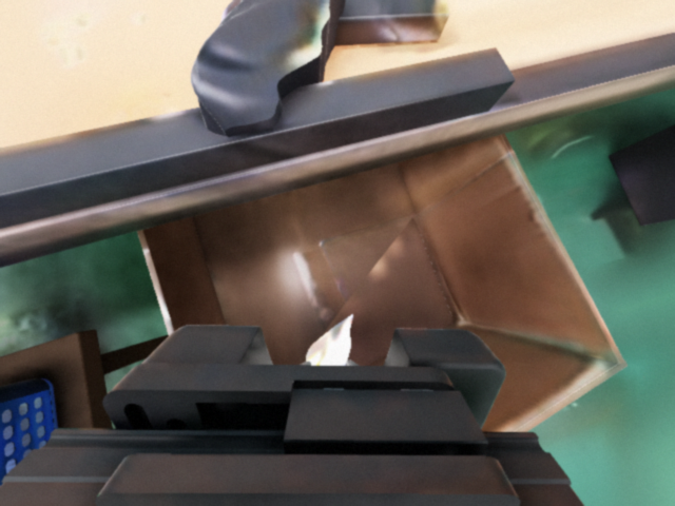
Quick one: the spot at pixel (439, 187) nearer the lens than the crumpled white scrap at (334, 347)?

No

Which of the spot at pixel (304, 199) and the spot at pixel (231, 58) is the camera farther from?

spot at pixel (304, 199)

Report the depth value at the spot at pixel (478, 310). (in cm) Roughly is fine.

30

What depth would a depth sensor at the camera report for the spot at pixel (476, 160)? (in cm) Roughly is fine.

24

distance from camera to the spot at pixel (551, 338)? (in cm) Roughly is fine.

22

